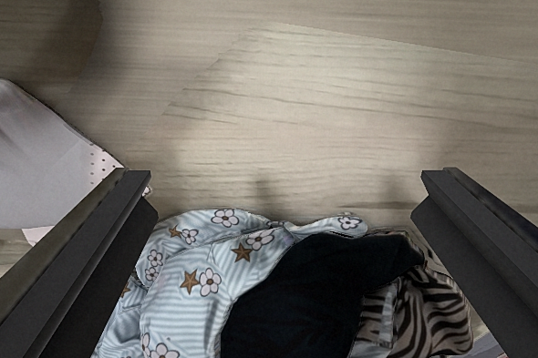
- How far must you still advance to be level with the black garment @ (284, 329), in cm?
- 4.2cm
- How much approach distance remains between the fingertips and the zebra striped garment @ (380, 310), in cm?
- 6.0cm
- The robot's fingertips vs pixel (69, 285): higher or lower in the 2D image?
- higher
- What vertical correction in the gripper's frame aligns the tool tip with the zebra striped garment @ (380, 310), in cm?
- 16.7cm down
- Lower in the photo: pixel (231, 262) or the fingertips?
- pixel (231, 262)
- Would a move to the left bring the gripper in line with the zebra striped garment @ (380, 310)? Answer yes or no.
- no
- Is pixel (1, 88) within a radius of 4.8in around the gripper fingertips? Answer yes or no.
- no
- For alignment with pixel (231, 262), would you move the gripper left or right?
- left
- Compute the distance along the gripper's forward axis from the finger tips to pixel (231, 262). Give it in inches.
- 2.6in
